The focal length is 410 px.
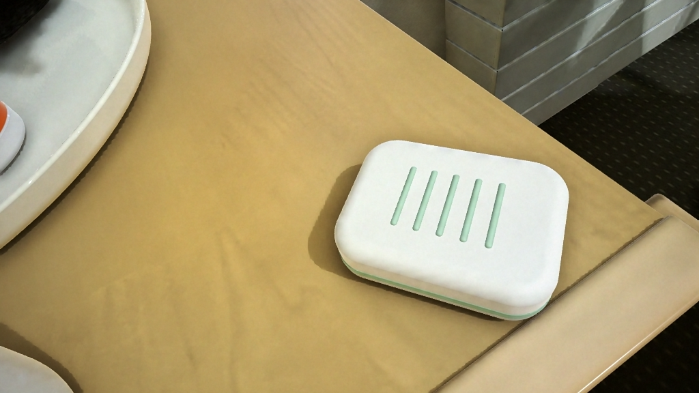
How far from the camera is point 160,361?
11.7 cm

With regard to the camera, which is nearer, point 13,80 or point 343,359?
point 343,359

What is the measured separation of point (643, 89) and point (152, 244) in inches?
48.67

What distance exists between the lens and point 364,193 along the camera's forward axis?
11.4cm

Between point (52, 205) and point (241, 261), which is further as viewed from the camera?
point (52, 205)

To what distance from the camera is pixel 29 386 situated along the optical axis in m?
0.088

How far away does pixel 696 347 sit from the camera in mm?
704

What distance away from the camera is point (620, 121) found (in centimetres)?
99.0

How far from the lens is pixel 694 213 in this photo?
833 mm

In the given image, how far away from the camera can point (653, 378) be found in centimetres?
69.2

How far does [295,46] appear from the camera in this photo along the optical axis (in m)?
0.191

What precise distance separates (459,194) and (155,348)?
9.7cm

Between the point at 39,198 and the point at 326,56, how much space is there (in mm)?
125

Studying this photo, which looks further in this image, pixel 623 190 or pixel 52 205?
pixel 52 205

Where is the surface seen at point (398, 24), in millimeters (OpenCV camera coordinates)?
(75, -265, 630)

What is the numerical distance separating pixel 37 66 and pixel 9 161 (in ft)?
0.233

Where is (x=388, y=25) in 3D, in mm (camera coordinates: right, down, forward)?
(18, -78, 186)

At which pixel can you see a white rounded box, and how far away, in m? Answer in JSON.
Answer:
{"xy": [513, 230], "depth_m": 0.099}
